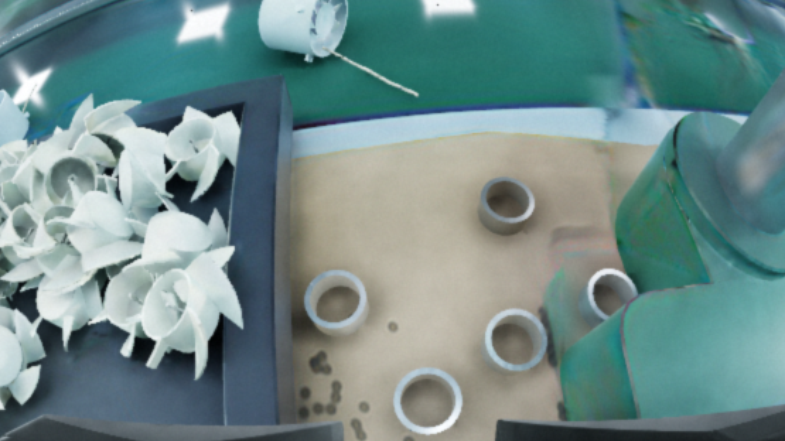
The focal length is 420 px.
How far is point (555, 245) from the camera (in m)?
0.177
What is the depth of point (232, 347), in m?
0.129
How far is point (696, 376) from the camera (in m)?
0.101
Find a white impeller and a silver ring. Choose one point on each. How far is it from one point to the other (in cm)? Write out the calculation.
White impeller: at (68, 209), depth ≈ 13.7 cm
Silver ring: at (403, 383), depth ≈ 14.2 cm
Difference in the image plane ≈ 15.5 cm
Depth difference = 14.2 − 13.7 = 0.5 cm
Total distance = √(difference in the image plane² + depth difference²) = √(15.5² + 0.5²) = 15.5 cm
